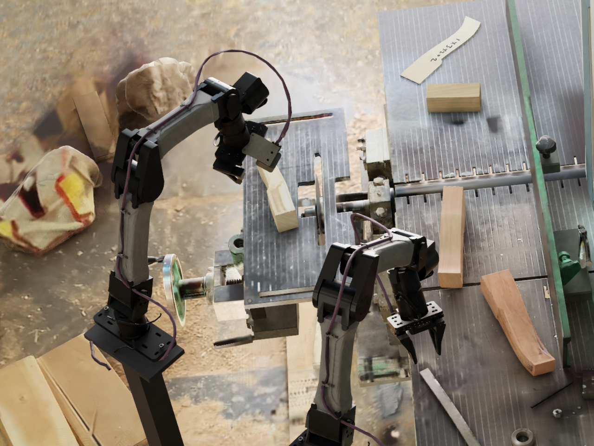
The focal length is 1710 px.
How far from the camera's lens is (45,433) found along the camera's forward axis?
4.626 metres

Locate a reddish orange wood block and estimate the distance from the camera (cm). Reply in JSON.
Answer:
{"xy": [527, 337], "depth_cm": 347.4}

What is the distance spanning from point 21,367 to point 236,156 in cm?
145.5

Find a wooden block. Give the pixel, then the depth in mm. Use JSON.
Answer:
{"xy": [459, 91], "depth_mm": 4014}

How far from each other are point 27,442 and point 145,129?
1.492m

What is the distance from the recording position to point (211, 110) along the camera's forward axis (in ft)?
11.388

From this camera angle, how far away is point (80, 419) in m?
4.707

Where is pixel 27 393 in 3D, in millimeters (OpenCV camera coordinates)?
(-746, 472, 4733)

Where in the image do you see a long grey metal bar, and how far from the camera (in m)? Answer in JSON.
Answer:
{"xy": [444, 399], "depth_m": 3.427}

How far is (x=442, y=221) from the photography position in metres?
3.712

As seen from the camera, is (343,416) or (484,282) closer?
(343,416)

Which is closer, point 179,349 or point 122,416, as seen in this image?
point 179,349

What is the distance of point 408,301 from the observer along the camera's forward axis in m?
3.321

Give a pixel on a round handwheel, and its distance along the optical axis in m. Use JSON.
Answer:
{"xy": [176, 302], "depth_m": 4.046}

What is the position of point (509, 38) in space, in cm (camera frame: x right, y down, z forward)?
(52.3, -45.3, 420.0)

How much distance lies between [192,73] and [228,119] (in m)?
1.922

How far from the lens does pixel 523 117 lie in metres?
3.966

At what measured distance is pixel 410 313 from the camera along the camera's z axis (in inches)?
132.38

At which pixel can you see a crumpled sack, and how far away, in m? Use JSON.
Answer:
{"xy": [29, 227], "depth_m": 5.133}

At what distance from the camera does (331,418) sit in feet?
10.499

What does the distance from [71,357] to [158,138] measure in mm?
1623
